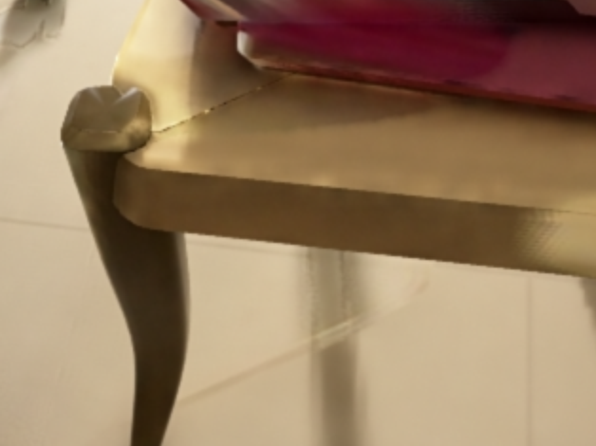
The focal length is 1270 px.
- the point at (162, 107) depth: 0.76 meters.
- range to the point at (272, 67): 0.78 meters.
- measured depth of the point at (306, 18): 0.78 meters.
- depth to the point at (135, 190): 0.76 meters.
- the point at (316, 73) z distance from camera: 0.77 meters.
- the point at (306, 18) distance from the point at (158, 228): 0.16 meters.
